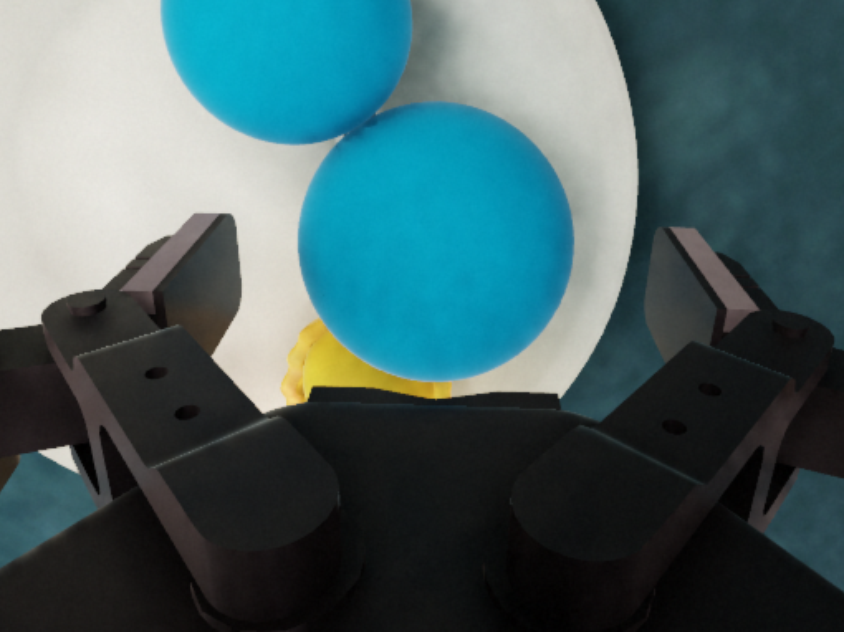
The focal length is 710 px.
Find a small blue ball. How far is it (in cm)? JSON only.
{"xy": [245, 35], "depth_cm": 12.5}
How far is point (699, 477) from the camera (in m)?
0.066
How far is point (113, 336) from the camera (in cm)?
9.6
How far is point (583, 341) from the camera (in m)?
0.190
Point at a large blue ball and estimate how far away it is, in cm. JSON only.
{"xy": [437, 270], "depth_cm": 13.2}
